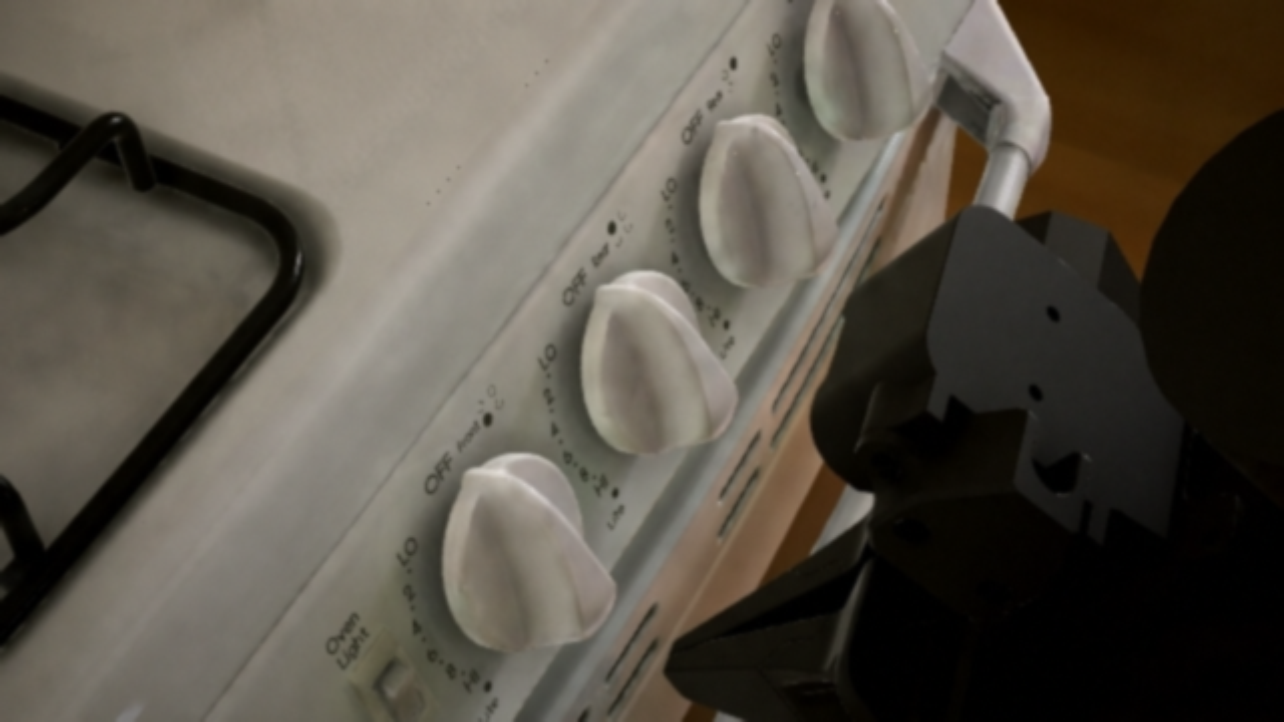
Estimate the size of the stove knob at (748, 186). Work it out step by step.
Real size: about 5.2 cm
Edge pixels: (719, 122), (791, 280)
Apparent size = sqrt((791 - 719)^2 + (280 - 122)^2) = 174 px
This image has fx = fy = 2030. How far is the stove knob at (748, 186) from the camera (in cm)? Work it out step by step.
Depth = focal length * real size / apparent size = 2030 * 5.2 / 174 = 60.7 cm
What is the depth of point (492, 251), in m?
0.52
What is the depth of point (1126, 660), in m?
0.36
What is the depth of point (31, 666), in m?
0.43
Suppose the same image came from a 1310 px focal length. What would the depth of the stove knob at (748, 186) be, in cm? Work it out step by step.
Depth = focal length * real size / apparent size = 1310 * 5.2 / 174 = 39.1 cm
